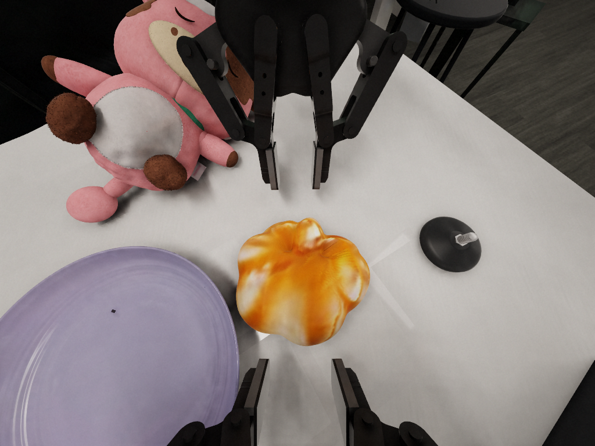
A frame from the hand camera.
- Tell which is farther away: the spot at pixel <365, 193> or the spot at pixel <328, 377>.
- the spot at pixel <365, 193>
- How far does the spot at pixel <277, 200> lie from the point of view of this shot?
- 0.205 metres
- How far does the spot at pixel <434, 1> lie from the point of view of this shot?
- 0.649 metres
- i need the depth for the spot at pixel <208, 207>
- 0.203 metres
- So how far away from us is the spot at pixel <85, 94> in this picture?
- 0.160 metres
- Let me know the depth of the spot at pixel <582, 425>.
- 0.131 metres
- Estimate how far the spot at pixel <277, 200> lies from the spot at pixel <365, 193> in the physical scene.
- 0.100 metres
